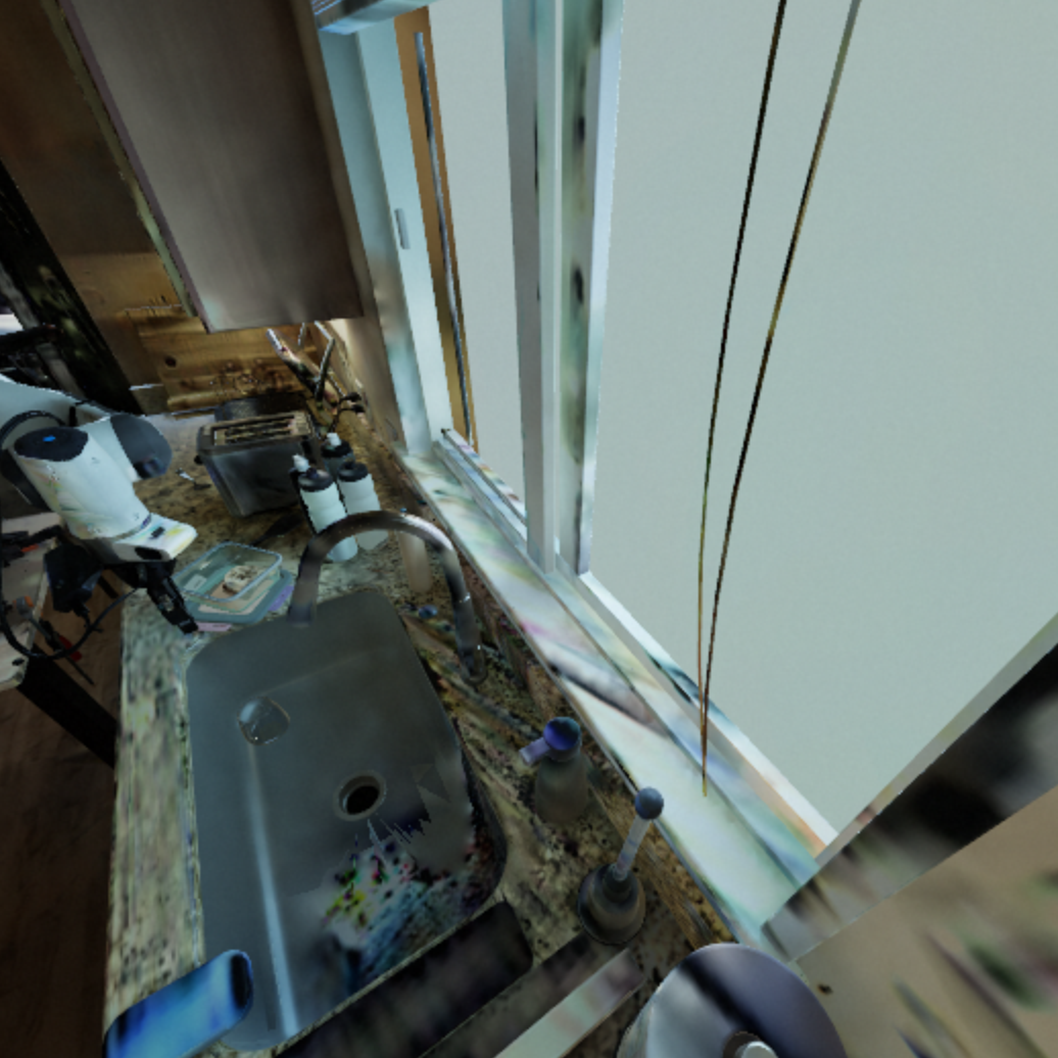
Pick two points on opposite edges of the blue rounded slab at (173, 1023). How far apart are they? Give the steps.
Actual span ≈ 8.9 cm
Edge pixels: (153, 992), (194, 1055)
Apparent span = √((194 − 153)² + (1055 − 992)²) = 75 px
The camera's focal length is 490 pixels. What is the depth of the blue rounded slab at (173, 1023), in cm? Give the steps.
Depth = focal length × actual span ÷ apparent span = 490 × 8.9 ÷ 75 = 58.1 cm
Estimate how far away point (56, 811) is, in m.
1.56
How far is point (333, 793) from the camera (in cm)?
101.0
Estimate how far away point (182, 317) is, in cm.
158.9
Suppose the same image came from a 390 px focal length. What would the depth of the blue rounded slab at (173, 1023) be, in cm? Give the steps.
Depth = focal length × actual span ÷ apparent span = 390 × 8.9 ÷ 75 = 46.3 cm
